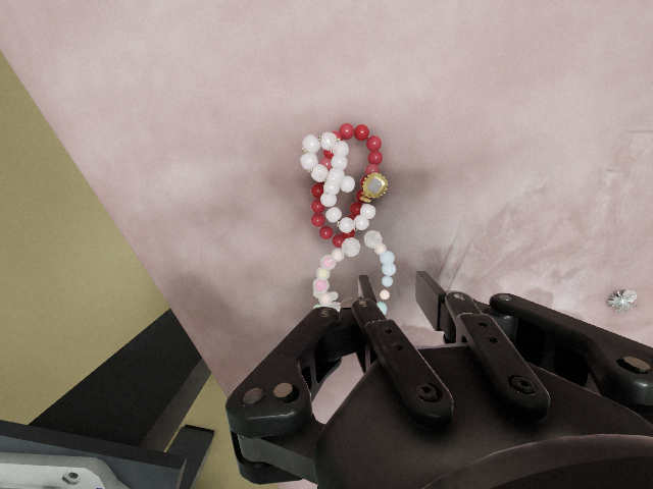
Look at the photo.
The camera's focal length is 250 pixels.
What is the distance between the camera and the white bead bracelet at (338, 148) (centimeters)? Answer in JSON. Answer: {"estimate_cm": 15.4}
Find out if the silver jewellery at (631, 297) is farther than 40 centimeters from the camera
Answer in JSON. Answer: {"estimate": false}
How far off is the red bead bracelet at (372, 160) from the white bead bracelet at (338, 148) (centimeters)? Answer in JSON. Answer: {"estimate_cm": 2.5}
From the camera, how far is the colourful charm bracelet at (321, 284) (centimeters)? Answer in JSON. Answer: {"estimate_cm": 18.3}
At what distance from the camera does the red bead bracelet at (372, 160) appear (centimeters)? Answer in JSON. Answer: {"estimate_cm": 16.3}
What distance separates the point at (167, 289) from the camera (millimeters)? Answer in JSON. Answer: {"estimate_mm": 215}
